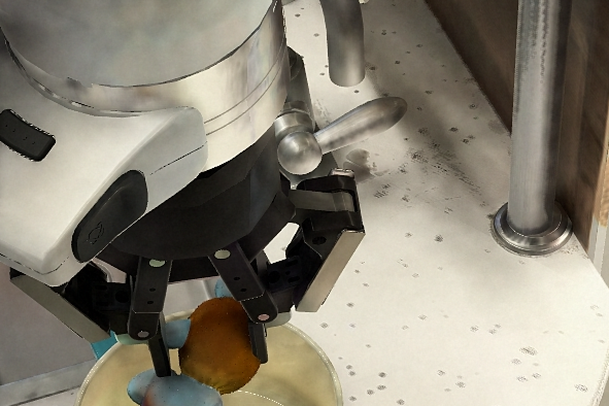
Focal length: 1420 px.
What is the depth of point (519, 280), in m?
0.77
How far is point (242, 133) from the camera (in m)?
0.45
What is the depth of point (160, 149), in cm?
42.9
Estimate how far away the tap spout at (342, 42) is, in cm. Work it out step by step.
True size ~ 1.8 cm
Edge pixels: (326, 44), (363, 40)
Apparent size = sqrt((363 - 326)**2 + (44 - 40)**2) = 37 px
Depth = focal length * true size / apparent size = 1420 * 1.8 / 37 = 69.1 cm
